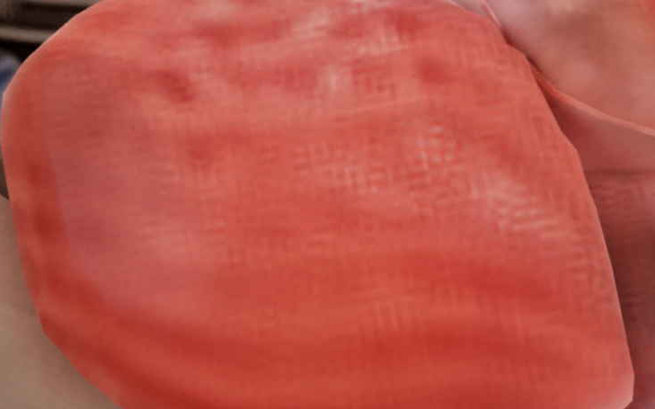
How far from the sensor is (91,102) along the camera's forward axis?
8.8cm

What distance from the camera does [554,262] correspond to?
7.5 centimetres

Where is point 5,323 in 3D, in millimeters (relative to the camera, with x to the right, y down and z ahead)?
(-74, 27, 120)

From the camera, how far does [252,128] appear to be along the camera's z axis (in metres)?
0.081

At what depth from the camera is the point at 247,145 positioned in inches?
3.18

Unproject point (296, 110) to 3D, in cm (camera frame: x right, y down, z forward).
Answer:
(-0.5, -1.5, 8.1)

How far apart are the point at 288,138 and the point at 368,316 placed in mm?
29

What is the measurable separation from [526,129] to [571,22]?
0.066 feet

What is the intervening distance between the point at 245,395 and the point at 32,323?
0.242 feet

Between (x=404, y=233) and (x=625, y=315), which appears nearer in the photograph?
(x=404, y=233)

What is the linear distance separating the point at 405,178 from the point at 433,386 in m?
0.030

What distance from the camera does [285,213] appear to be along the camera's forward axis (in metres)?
0.078

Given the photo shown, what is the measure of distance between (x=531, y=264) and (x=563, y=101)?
3.0cm

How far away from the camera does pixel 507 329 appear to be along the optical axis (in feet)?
0.241

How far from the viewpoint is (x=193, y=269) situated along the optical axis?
0.262ft

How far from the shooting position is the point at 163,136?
0.084 meters

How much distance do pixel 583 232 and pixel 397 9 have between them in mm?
45

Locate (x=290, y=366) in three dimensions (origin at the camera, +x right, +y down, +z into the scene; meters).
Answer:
(-0.005, 0.024, 0.075)

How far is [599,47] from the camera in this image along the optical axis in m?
0.081
